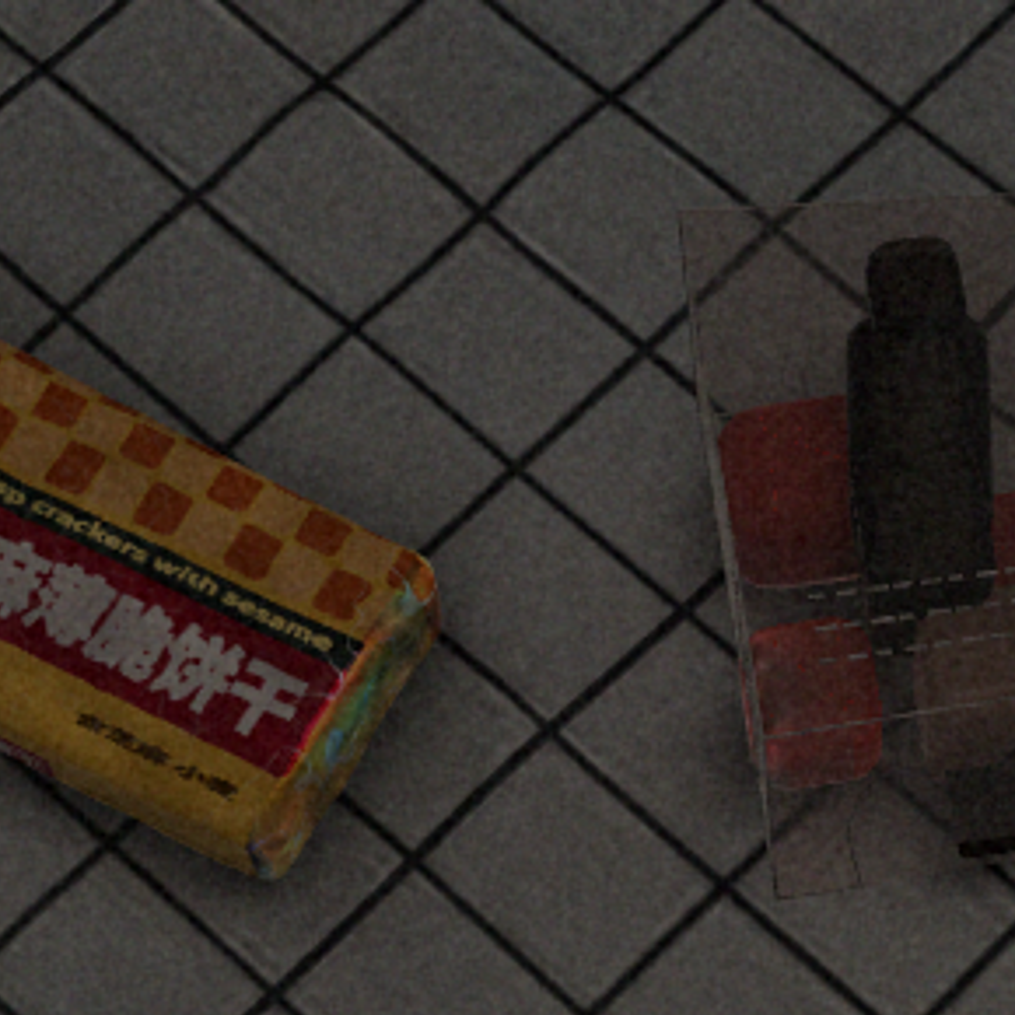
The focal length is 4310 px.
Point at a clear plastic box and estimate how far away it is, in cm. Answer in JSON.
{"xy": [929, 484], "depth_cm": 78.3}
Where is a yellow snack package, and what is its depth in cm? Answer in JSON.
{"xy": [106, 614], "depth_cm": 85.0}
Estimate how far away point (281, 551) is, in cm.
85.2
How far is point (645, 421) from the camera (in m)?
0.887
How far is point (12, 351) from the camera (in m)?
0.875
